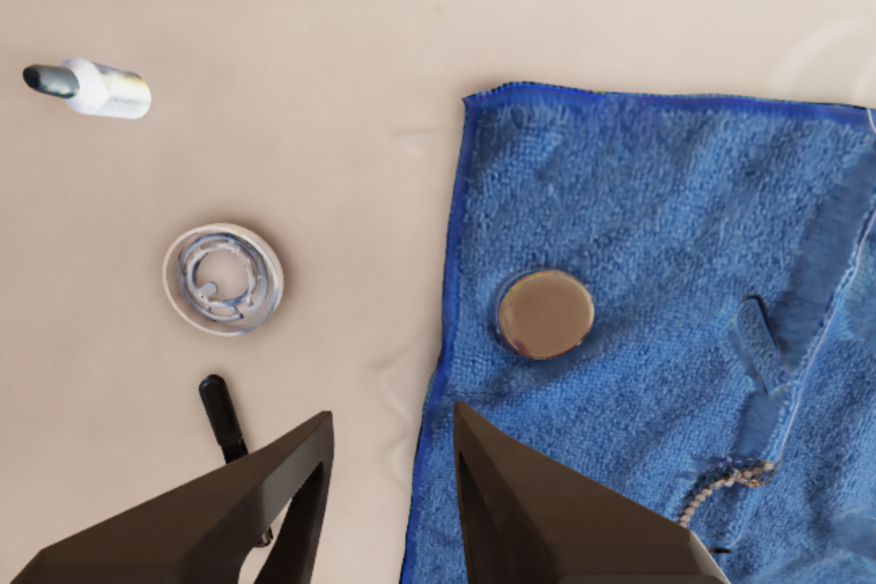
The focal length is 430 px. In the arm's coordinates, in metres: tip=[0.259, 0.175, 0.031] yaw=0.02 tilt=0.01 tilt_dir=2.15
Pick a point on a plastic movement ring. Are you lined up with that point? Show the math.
Plastic movement ring: at (212, 287)
Going straight down, the gripper lands at: (402, 326)
Gap right in the picture: about -0.080 m
Gap up in the picture: about 0.021 m
Picture right, in the arm's axes = (cos(yaw), sin(yaw)) = (cos(0.02), sin(0.02)) = (1.000, 0.020)
Picture up, in the arm's axes = (-sin(yaw), cos(yaw)) = (-0.020, 1.000)
Move = gap right * picture right + gap up * picture up = -0.080 * (1.000, 0.020) + 0.021 * (-0.020, 1.000) = (-0.080, 0.019) m
New position = tip + move = (0.259, 0.175) + (-0.080, 0.019) = (0.179, 0.194) m
Length of the move = sqrt((-0.080)^2 + 0.019^2) = 0.082 m
Lined up (within 0.02 m)? 0.082 >= 0.02, so no
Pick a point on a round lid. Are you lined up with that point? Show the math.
Round lid: at (187, 310)
Going straight down, the gripper lands at: (402, 326)
Gap right in the picture: about -0.093 m
Gap up in the picture: about 0.010 m
Picture right, in the arm's axes = (cos(yaw), sin(yaw)) = (cos(0.02), sin(0.02)) = (1.000, 0.020)
Picture up, in the arm's axes = (-sin(yaw), cos(yaw)) = (-0.020, 1.000)
Move = gap right * picture right + gap up * picture up = -0.093 * (1.000, 0.020) + 0.010 * (-0.020, 1.000) = (-0.093, 0.008) m
New position = tip + move = (0.259, 0.175) + (-0.093, 0.008) = (0.166, 0.183) m
Length of the move = sqrt((-0.093)^2 + 0.008^2) = 0.093 m
Lined up (within 0.02 m)? 0.093 >= 0.02, so no
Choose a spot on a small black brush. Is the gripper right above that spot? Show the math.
Small black brush: at (212, 395)
Going straight down, the gripper lands at: (402, 326)
Gap right in the picture: about -0.089 m
Gap up in the picture: about -0.033 m
Picture right, in the arm's axes = (cos(yaw), sin(yaw)) = (cos(0.02), sin(0.02)) = (1.000, 0.020)
Picture up, in the arm's axes = (-sin(yaw), cos(yaw)) = (-0.020, 1.000)
Move = gap right * picture right + gap up * picture up = -0.089 * (1.000, 0.020) + (-0.033) * (-0.020, 1.000) = (-0.088, -0.035) m
New position = tip + move = (0.259, 0.175) + (-0.088, -0.035) = (0.171, 0.140) m
Length of the move = sqrt((-0.088)^2 + (-0.035)^2) = 0.095 m
Lined up (within 0.02 m)? 0.095 >= 0.02, so no
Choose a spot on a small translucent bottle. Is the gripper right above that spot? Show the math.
Small translucent bottle: at (116, 98)
Going straight down, the gripper lands at: (402, 326)
Gap right in the picture: about -0.095 m
Gap up in the picture: about 0.092 m
Picture right, in the arm's axes = (cos(yaw), sin(yaw)) = (cos(0.02), sin(0.02)) = (1.000, 0.020)
Picture up, in the arm's axes = (-sin(yaw), cos(yaw)) = (-0.020, 1.000)
Move = gap right * picture right + gap up * picture up = -0.095 * (1.000, 0.020) + 0.092 * (-0.020, 1.000) = (-0.097, 0.090) m
New position = tip + move = (0.259, 0.175) + (-0.097, 0.090) = (0.162, 0.265) m
Length of the move = sqrt((-0.097)^2 + 0.090^2) = 0.132 m
Lined up (within 0.02 m)? 0.132 >= 0.02, so no
